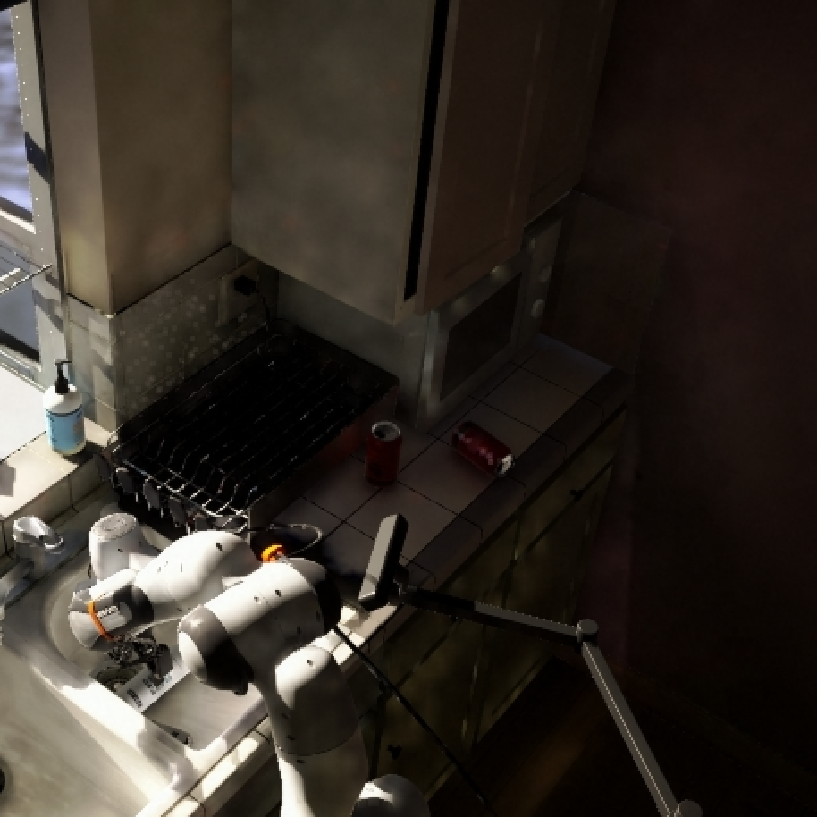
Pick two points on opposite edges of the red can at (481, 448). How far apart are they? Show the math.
Physical size ≈ 13.0 cm
Edge pixels: (456, 429), (510, 469)
Size in pixels = √((510 − 456)² + (469 − 429)²) = 67 px
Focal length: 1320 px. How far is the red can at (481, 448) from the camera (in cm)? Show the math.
Depth = focal length × physical size ÷ size in pixels = 1320 × 13.0 ÷ 67 = 256.1 cm
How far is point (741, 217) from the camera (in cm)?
245.9
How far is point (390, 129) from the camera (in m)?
2.080
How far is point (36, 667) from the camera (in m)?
2.168
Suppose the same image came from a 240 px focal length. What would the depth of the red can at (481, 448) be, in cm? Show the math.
Depth = focal length × physical size ÷ size in pixels = 240 × 13.0 ÷ 67 = 46.6 cm
